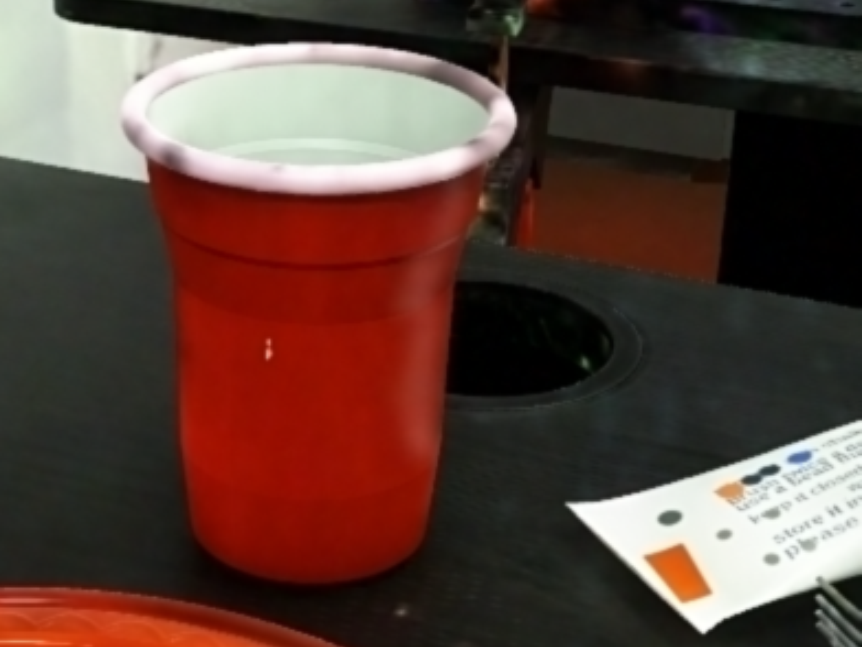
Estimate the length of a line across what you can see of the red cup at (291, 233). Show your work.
Real span: about 11.5 cm
Opposite edges: (219, 558), (334, 44)
Span in pixels = sqrt((334 - 219)^2 + (558 - 44)^2) = 527 px
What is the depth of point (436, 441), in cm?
42.9
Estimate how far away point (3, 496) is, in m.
0.467
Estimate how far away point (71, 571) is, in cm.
43.8
